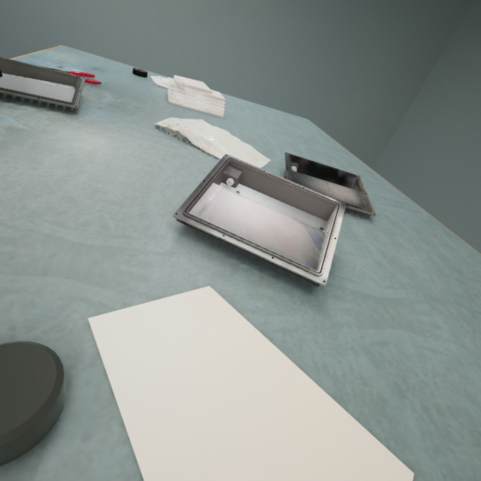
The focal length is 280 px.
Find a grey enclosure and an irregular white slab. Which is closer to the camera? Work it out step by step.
Grey enclosure: pixel (306, 234), depth ~ 40.8 cm
Irregular white slab: pixel (206, 140), depth ~ 70.9 cm
Comparison: 40.8 < 70.9
Answer: grey enclosure
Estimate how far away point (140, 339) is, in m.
0.260
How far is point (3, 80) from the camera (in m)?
0.618
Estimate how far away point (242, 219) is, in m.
0.403
